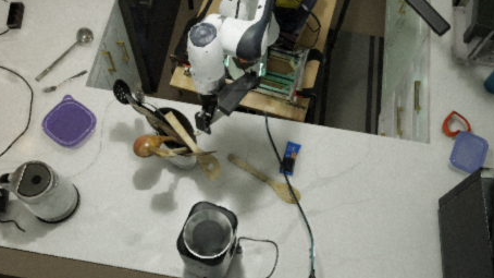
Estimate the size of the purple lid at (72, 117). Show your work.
True size ~ 16.2 cm
Opposite edges: (52, 139), (84, 106)
Size in the image = sqrt((84 - 52)**2 + (139 - 106)**2) = 46 px
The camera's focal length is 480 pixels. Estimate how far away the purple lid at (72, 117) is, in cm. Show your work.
Distance from the camera = focal length * true size / size in the image = 480 * 16.2 / 46 = 169.0 cm
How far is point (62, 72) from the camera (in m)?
1.851
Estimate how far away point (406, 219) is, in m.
1.656
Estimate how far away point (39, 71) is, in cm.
184.9
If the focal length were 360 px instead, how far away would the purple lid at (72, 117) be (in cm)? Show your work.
Distance from the camera = focal length * true size / size in the image = 360 * 16.2 / 46 = 126.8 cm
